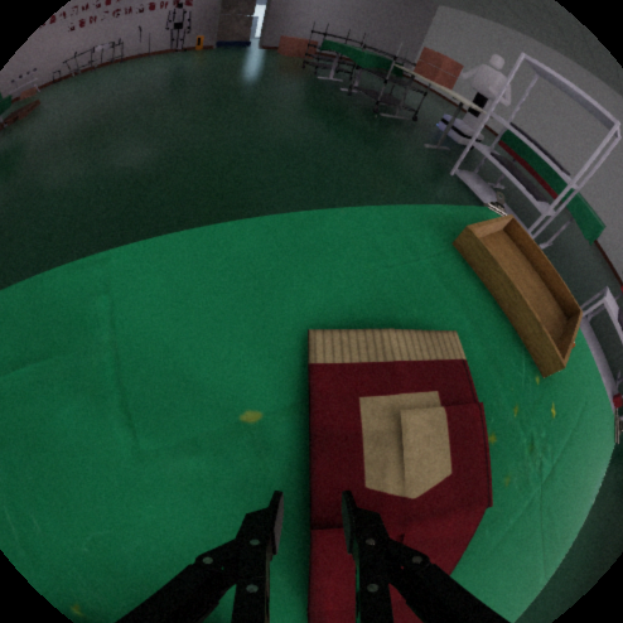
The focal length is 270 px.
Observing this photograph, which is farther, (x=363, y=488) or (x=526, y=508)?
(x=526, y=508)

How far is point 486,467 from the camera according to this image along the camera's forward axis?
0.158 m

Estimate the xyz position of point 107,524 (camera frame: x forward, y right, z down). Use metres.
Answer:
(0.113, -0.149, 0.155)

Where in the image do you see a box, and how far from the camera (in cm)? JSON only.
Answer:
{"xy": [486, 249], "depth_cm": 30.0}

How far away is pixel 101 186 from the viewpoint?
1.161 meters

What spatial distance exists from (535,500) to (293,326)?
0.345 m

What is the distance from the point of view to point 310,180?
4.921 feet

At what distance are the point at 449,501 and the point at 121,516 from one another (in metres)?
0.237

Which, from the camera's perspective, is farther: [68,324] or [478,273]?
[478,273]

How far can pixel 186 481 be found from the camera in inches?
5.90

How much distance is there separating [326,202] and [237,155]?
68.8 cm

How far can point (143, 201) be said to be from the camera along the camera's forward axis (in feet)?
3.804

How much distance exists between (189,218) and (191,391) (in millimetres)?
1204

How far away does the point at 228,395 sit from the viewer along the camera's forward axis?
0.618ft

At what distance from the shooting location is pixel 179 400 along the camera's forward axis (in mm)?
177

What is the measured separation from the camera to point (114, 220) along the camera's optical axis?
1.063m

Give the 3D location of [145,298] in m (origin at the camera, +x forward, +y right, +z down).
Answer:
(0.209, -0.146, -0.012)

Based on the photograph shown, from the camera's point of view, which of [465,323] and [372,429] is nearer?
[372,429]
